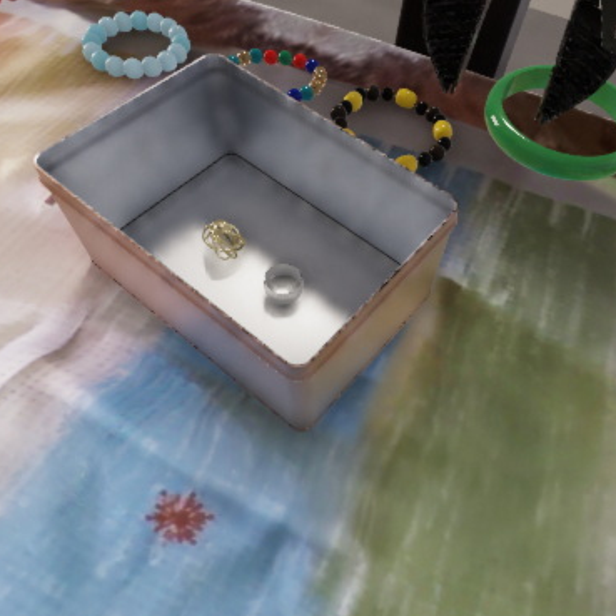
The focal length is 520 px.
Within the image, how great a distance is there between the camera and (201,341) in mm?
234

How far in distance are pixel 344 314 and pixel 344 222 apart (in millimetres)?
56

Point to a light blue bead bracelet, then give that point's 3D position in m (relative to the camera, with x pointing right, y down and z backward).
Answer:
[114, 64], at (-0.123, -0.155, -0.351)

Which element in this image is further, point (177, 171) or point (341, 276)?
point (177, 171)

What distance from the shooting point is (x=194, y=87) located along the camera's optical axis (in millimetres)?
269

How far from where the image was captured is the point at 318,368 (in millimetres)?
180

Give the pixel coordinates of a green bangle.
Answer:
(545,164)

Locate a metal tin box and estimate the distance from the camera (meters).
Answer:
(396, 221), 0.251 meters

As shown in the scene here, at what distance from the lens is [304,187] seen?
28.8cm

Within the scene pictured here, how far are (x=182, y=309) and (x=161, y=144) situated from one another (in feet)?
0.337

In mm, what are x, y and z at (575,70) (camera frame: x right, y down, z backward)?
(116, -103, -220)

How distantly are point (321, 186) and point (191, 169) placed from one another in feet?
0.253

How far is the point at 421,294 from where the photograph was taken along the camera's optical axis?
0.249 meters

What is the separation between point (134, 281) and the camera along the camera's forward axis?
242 mm

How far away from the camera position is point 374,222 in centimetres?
26.4

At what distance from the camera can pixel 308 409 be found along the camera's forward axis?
0.684 feet

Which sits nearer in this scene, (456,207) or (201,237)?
(456,207)

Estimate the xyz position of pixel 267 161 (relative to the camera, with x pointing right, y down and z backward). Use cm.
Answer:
(-2.2, -8.2, -29.6)

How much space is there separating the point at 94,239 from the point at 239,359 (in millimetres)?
88

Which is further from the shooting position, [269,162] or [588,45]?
[269,162]
